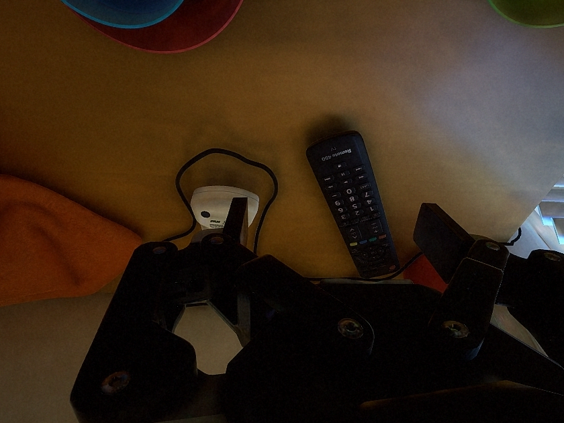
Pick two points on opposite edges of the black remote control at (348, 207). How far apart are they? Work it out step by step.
True size ~ 5.1 cm
Edges: (331, 213), (380, 197)
Size in the image = sqrt((380 - 331)**2 + (213 - 197)**2) = 52 px
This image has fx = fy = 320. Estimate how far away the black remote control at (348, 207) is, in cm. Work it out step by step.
Depth = focal length * true size / size in the image = 320 * 5.1 / 52 = 31.4 cm
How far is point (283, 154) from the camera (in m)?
0.304
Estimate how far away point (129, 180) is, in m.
0.320
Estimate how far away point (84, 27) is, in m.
0.226
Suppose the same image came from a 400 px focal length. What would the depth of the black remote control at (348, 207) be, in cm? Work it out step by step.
Depth = focal length * true size / size in the image = 400 * 5.1 / 52 = 39.2 cm
